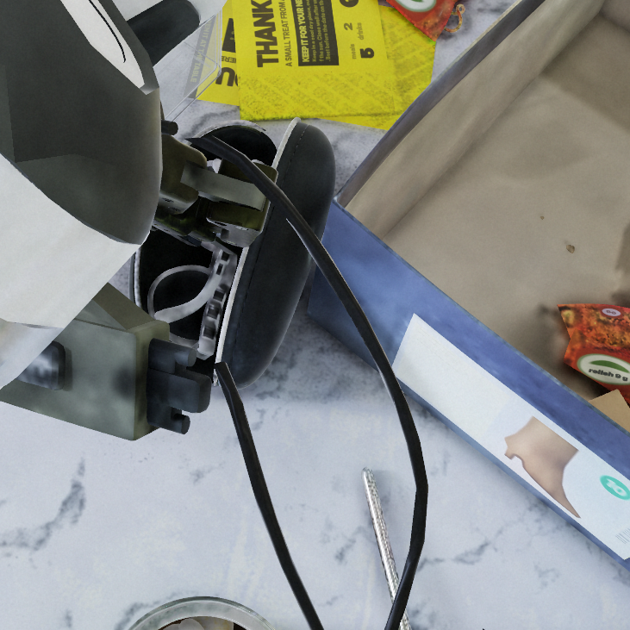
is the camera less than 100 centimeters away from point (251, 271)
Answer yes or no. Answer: Yes.
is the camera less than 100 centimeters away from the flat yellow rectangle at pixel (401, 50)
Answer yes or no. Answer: Yes.
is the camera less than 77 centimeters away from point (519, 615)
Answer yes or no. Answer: Yes.
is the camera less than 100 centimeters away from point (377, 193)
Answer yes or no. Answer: Yes.
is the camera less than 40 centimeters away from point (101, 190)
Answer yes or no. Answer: Yes.
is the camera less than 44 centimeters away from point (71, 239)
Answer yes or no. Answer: Yes.
